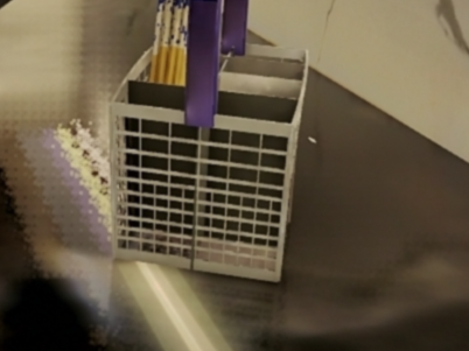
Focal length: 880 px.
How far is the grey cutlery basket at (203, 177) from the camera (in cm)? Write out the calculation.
Physical size ≈ 13.8 cm
Edge pixels: (112, 99), (299, 121)
Apparent size = √((299 − 112)² + (121 − 99)²) = 188 px
Distance = focal length × physical size ÷ apparent size = 880 × 13.8 ÷ 188 = 64.6 cm
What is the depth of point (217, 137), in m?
0.68
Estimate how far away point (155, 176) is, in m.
0.70
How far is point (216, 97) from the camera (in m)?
0.62
